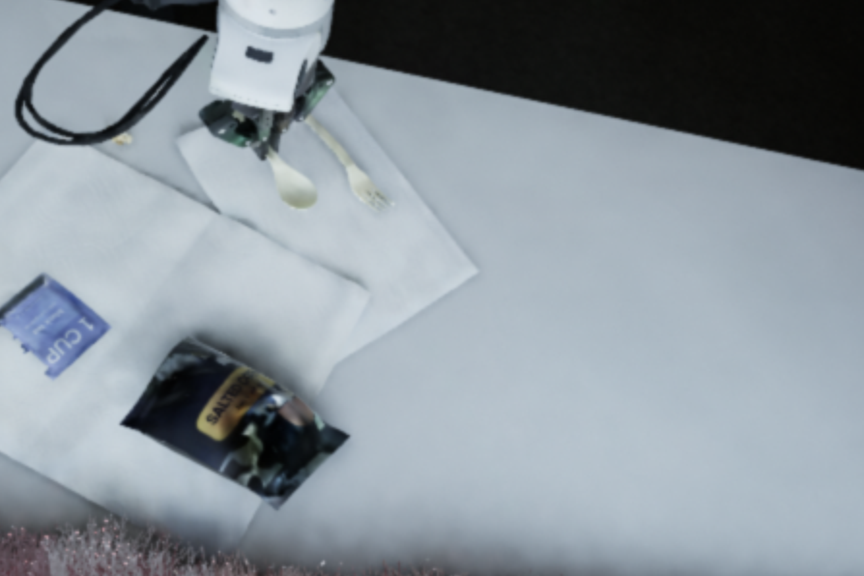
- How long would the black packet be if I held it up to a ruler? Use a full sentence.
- The span of the black packet along its longest direction is 15.7 cm.
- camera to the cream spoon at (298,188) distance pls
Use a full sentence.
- The distance from the camera to the cream spoon at (298,188) is 88.6 cm.
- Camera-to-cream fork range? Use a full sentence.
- The cream fork lies at roughly 94.6 cm from the camera.
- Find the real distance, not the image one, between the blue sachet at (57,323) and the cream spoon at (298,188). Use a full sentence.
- The actual distance between the blue sachet at (57,323) and the cream spoon at (298,188) is close to 24.7 cm.
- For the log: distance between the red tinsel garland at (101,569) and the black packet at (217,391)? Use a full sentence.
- The distance separating the red tinsel garland at (101,569) and the black packet at (217,391) is roughly 15.7 cm.
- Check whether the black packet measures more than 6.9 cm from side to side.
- yes
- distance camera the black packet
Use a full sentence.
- From where the picture was taken, the black packet is about 75.1 cm away.
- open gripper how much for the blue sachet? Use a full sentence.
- A gripper closing on the blue sachet needs an opening of about 8.1 cm.
